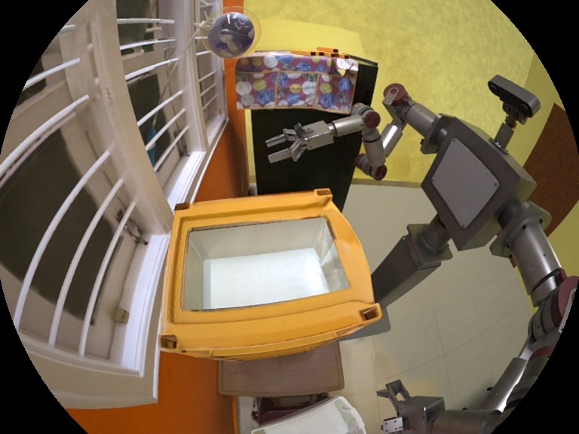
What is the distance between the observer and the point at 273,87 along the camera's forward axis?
2.553ft

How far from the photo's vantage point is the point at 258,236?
0.463m

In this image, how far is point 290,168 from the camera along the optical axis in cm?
113.4

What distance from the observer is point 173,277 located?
0.948 feet

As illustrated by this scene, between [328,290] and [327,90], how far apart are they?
830 mm

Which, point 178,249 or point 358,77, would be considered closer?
point 178,249

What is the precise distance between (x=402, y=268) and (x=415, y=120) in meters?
0.560

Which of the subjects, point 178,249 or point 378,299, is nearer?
point 178,249

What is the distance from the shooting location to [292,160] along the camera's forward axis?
3.601 ft

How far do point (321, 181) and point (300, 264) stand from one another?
2.672ft

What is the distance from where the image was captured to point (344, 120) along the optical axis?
21.55 inches

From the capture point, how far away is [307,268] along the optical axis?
1.608ft

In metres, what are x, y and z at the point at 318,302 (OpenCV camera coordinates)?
(0.044, 0.131, 0.292)

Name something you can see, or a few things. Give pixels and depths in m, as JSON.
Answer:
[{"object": "purple balloon", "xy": [234, 32], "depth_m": 0.456}]

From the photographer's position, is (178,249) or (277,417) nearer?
(178,249)

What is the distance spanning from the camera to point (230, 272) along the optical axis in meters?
0.469

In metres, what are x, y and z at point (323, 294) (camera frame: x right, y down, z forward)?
(0.054, 0.122, 0.300)

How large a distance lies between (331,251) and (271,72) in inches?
30.32
